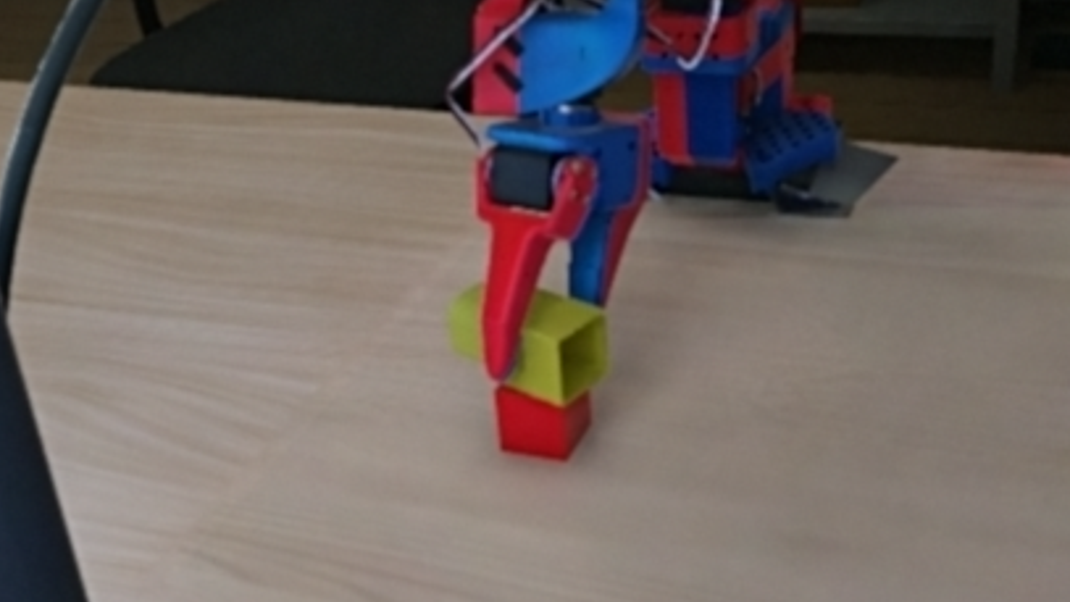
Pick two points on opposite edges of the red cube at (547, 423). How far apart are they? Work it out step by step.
Physical span ≈ 4.0 cm
Edges: (496, 420), (588, 426)
Span in pixels = √((588 - 496)² + (426 - 420)²) = 92 px
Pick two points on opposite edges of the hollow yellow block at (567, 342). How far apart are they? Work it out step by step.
Physical span ≈ 4.1 cm
Edges: (548, 399), (582, 302)
Span in pixels = √((582 - 548)² + (399 - 302)²) = 103 px
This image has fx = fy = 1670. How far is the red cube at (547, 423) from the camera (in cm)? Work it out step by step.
Distance = focal length · physical span / span in pixels = 1670 · 4.0 / 92 = 72.6 cm
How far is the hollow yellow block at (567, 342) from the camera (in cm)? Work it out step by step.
Distance = focal length · physical span / span in pixels = 1670 · 4.1 / 103 = 66.5 cm
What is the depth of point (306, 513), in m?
0.69
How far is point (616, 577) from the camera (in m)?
0.62
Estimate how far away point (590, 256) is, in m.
0.69
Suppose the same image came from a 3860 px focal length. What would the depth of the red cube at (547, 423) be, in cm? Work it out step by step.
Distance = focal length · physical span / span in pixels = 3860 · 4.0 / 92 = 167.8 cm
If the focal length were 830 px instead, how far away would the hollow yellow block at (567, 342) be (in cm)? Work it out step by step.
Distance = focal length · physical span / span in pixels = 830 · 4.1 / 103 = 33.0 cm
